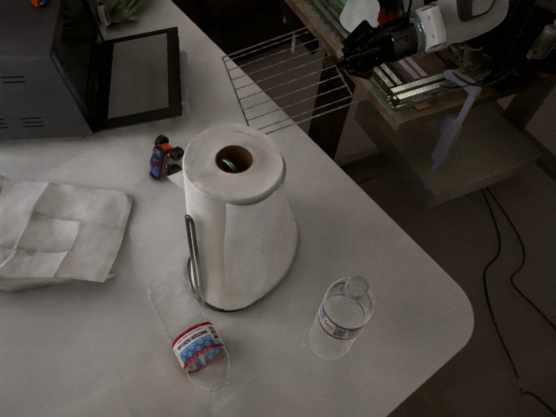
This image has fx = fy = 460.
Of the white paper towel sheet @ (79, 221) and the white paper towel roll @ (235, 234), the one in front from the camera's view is the white paper towel roll.
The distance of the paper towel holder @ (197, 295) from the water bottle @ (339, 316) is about 24.5 cm.
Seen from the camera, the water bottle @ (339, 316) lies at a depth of 56.9 cm.
